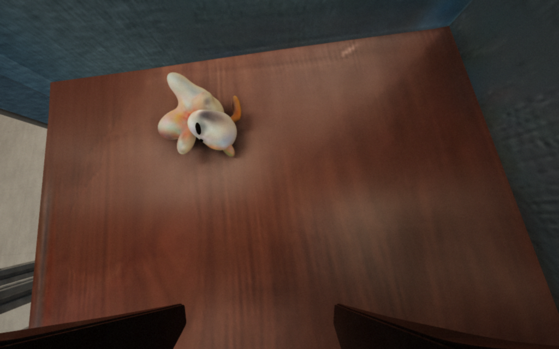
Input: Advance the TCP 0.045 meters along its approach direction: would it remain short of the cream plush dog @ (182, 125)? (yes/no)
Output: Yes.
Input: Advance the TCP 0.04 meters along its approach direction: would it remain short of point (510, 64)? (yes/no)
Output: Yes.
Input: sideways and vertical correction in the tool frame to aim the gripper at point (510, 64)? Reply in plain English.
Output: In the tool frame, pointing the fingers straight at point (510, 64) calls for a shift of 0.188 meters to the right and 0.146 meters up.
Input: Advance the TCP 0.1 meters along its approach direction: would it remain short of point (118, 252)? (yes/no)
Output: No.
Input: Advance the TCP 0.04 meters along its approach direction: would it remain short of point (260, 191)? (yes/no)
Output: Yes.
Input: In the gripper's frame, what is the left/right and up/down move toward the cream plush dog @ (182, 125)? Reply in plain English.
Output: The gripper should go 0.067 meters to the left and 0.100 meters up.
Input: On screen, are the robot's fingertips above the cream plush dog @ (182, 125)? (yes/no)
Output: No.
